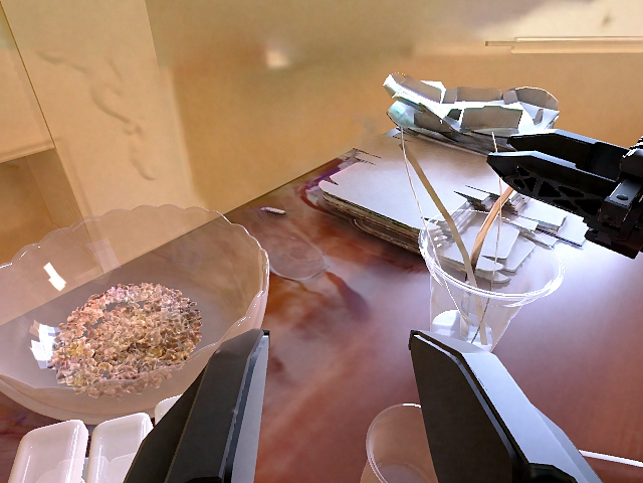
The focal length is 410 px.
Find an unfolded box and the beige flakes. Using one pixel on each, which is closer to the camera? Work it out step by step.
Unfolded box: pixel (415, 92), depth ≈ 70.1 cm
Beige flakes: pixel (116, 348), depth ≈ 30.8 cm
Compare the depths: 30.8 < 70.1
Closer: beige flakes
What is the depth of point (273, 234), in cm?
46.2
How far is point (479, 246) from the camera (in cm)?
32.5
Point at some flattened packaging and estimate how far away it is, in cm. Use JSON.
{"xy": [425, 132], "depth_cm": 64.8}
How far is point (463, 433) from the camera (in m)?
0.072
